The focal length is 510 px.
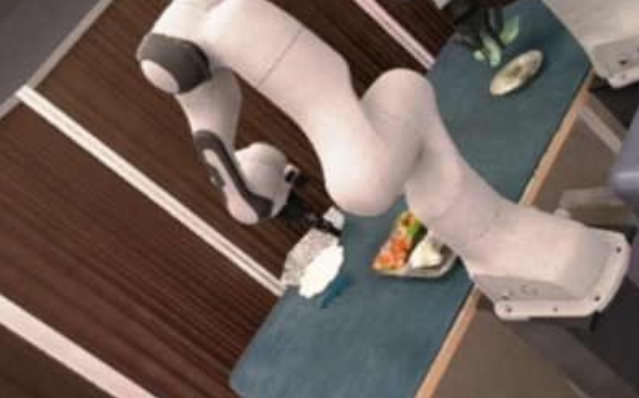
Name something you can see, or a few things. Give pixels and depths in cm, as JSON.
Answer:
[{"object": "white printed package", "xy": [425, 257], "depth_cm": 105.4}, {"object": "white scalloped mat", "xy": [314, 273], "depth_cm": 146.5}]

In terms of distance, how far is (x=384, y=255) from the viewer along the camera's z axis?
1.19m

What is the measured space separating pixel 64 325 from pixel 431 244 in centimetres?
104.1

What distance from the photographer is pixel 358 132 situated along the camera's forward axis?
68.8 cm

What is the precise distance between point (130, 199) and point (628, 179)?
55.78 inches

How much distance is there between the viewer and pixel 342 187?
691mm

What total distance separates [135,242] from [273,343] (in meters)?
0.60

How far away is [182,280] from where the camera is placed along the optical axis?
1.71m

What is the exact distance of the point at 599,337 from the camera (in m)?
0.84

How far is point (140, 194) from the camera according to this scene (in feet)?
5.70

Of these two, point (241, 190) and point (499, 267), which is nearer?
point (499, 267)

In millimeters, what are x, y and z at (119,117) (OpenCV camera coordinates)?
(-707, -287, 1725)

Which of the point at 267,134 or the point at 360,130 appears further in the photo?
the point at 267,134

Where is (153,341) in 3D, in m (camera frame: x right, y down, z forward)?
(-0.518, 0.444, 1.556)

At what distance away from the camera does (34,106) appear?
1.59 metres

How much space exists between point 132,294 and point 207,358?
321mm

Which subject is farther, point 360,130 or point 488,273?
point 488,273

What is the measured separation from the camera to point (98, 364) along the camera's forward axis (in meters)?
1.41
